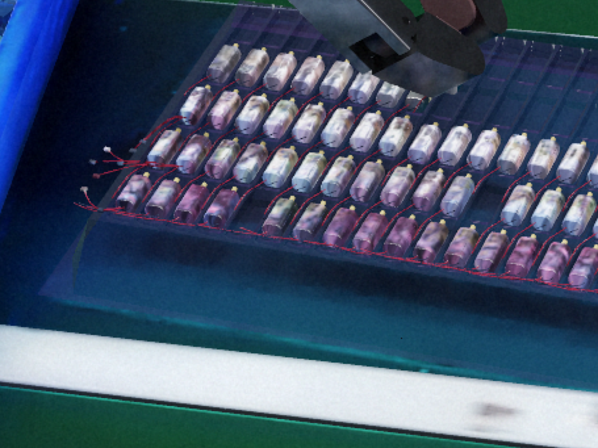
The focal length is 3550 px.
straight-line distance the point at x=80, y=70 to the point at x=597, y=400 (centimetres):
42
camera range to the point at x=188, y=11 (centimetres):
206
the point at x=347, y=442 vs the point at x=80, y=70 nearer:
point at x=347, y=442
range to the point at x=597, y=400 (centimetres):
175
